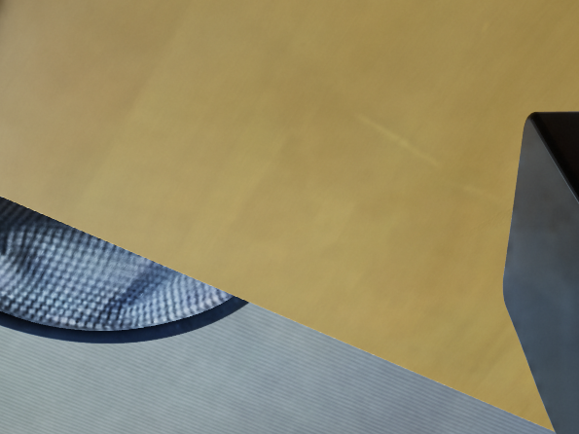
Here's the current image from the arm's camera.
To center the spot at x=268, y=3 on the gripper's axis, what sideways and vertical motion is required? right by 2.3 cm / down by 10.0 cm
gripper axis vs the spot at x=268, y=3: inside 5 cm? nope
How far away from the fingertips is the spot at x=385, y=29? about 33.4 cm
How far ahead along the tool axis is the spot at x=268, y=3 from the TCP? about 30.8 cm
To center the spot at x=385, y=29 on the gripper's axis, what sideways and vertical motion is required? right by 6.8 cm / down by 11.0 cm
